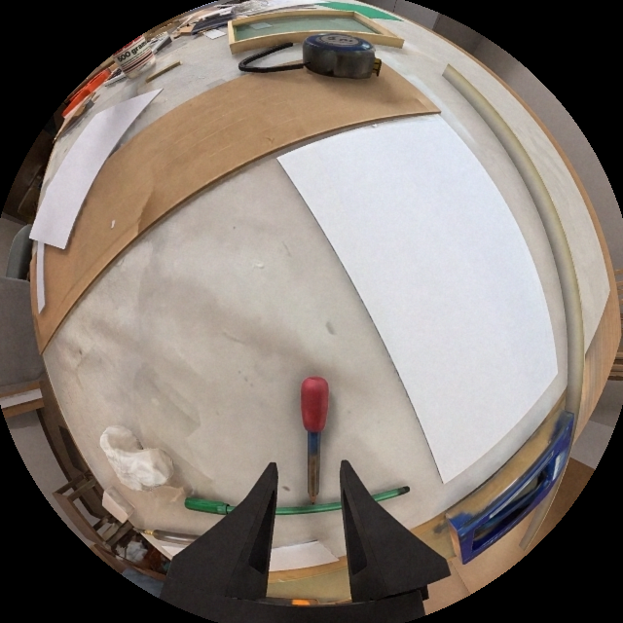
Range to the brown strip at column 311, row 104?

12.4 cm

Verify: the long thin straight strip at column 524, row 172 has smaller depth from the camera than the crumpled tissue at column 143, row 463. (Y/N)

N

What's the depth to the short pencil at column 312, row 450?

10.9 cm

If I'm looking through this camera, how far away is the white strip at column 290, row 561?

11.1 cm

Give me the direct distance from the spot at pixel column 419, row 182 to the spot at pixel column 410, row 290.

7.7 cm

